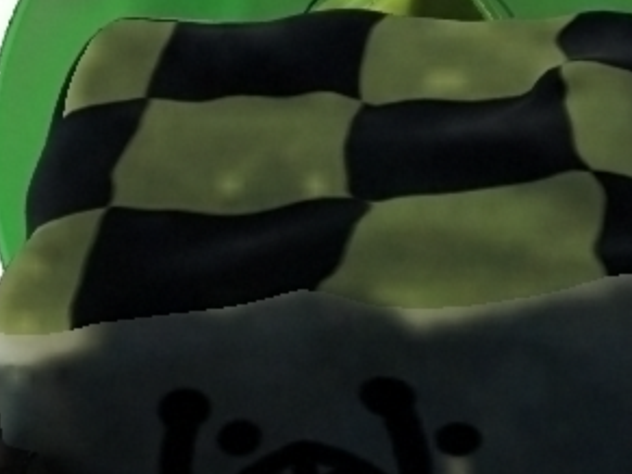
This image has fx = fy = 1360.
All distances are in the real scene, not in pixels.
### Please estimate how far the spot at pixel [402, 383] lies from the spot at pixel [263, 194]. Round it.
Roughly 3 cm

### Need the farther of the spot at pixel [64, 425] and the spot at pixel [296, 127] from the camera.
The spot at pixel [296, 127]

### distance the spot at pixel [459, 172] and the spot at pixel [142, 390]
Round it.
Roughly 4 cm

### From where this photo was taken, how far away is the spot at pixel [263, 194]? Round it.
Roughly 15 cm

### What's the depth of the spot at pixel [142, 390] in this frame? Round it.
Roughly 14 cm

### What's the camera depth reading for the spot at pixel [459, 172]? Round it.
Roughly 15 cm

